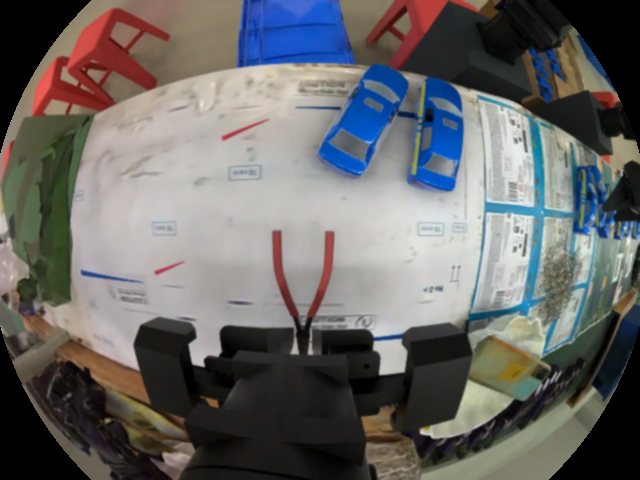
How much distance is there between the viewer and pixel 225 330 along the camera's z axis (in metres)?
0.116

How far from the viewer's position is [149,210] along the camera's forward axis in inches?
8.43

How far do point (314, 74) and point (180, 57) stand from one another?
1.249 meters

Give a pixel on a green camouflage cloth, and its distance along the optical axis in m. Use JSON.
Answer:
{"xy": [68, 189], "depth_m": 0.203}

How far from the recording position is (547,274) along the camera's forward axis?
235 millimetres

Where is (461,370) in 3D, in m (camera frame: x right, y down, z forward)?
(0.070, 0.064, 0.084)

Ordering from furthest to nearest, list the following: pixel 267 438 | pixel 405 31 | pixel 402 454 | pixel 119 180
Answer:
pixel 405 31 > pixel 119 180 > pixel 402 454 > pixel 267 438

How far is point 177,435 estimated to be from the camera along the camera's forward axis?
0.226 metres

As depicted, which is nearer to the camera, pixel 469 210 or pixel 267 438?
pixel 267 438

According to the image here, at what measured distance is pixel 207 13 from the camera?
0.731 m

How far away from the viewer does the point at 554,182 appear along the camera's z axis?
215 mm

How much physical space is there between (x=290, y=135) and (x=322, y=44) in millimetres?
439

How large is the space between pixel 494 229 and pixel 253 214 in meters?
0.282

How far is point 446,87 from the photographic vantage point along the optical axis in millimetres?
175

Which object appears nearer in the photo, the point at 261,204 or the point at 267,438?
the point at 267,438

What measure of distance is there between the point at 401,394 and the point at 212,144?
10.23 inches

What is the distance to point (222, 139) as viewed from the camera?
0.205 m

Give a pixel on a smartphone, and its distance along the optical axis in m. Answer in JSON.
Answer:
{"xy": [514, 372], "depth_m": 0.211}

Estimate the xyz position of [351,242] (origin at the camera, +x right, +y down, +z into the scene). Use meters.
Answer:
(0.031, 0.002, 0.225)
